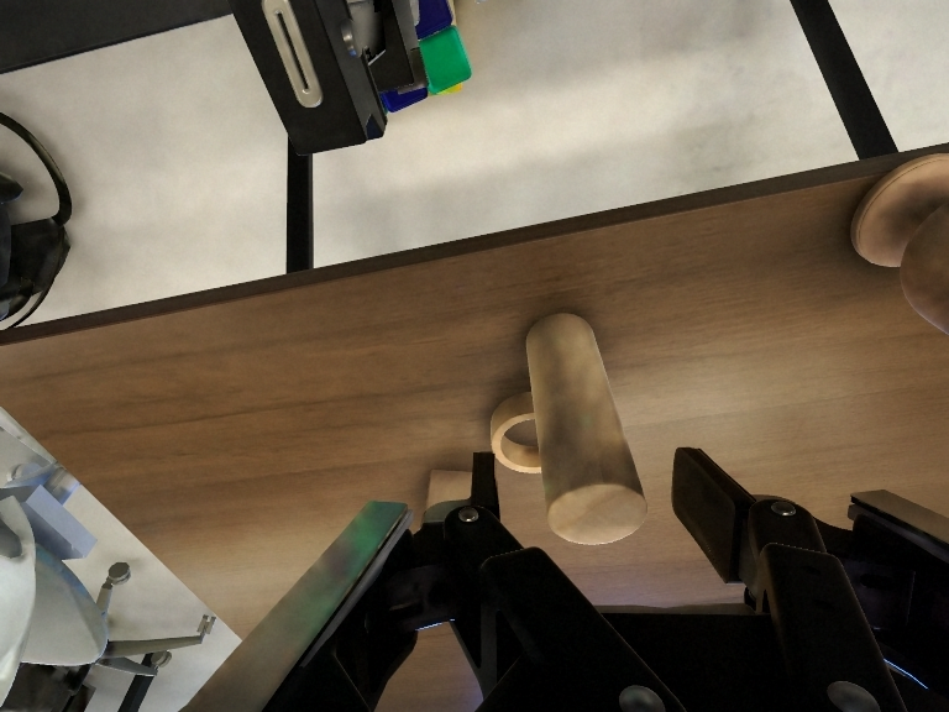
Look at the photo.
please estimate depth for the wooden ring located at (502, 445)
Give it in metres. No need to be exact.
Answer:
0.25 metres.
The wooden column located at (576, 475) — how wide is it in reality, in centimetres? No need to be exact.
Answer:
3 centimetres.
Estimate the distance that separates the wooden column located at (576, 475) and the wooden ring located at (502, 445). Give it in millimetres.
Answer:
103 millimetres.
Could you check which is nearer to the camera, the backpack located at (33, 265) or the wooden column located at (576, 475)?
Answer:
The wooden column.
